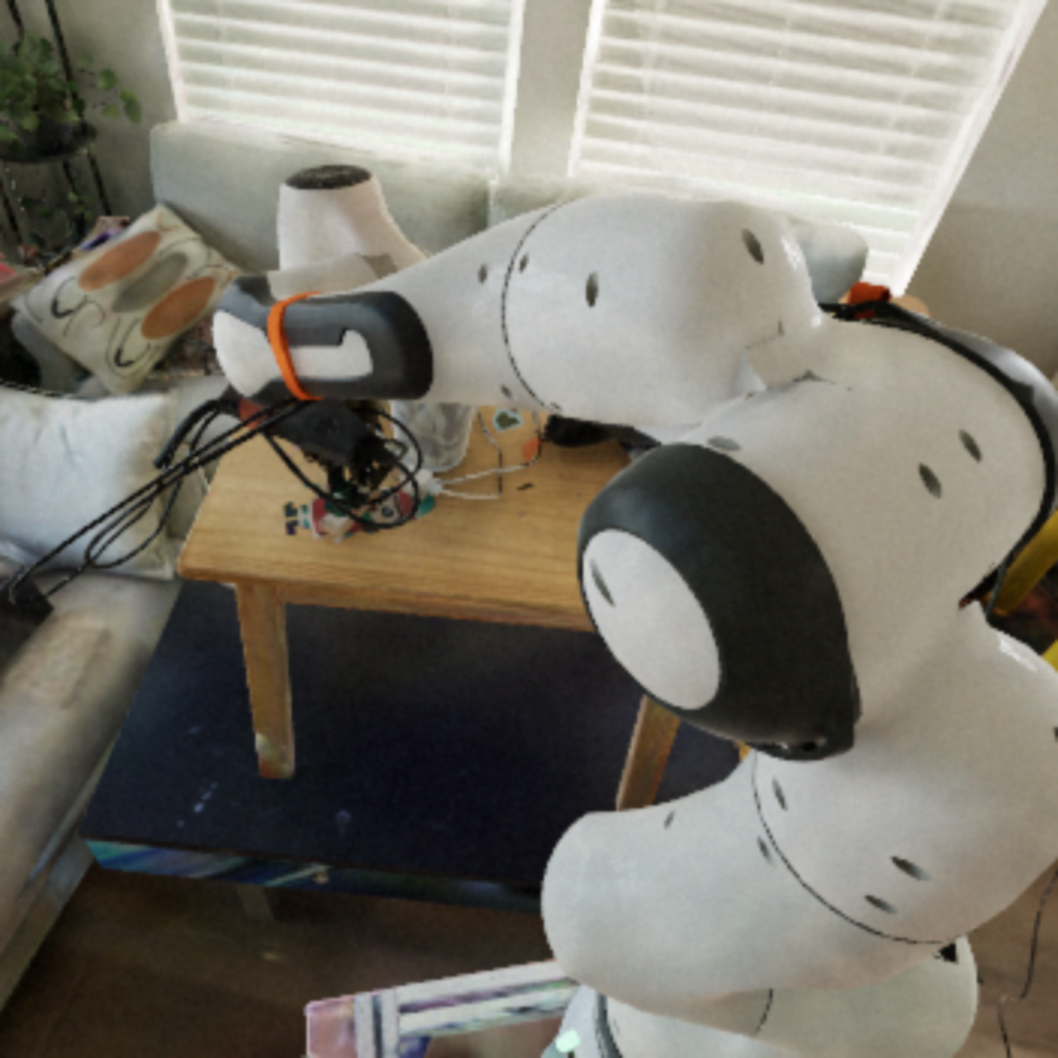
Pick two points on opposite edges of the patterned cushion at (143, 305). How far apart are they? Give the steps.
True span ≈ 28.5 cm
Edges: (90, 252), (179, 342)
Span in pixels = √((179 - 90)² + (342 - 252)²) = 127 px
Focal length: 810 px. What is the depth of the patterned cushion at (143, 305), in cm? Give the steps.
Distance = focal length · true span / span in pixels = 810 · 28.5 / 127 = 181.8 cm
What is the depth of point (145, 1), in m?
1.925
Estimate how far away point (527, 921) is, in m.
1.465
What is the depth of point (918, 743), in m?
0.286
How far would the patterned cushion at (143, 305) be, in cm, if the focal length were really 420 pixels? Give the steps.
Distance = focal length · true span / span in pixels = 420 · 28.5 / 127 = 94.3 cm
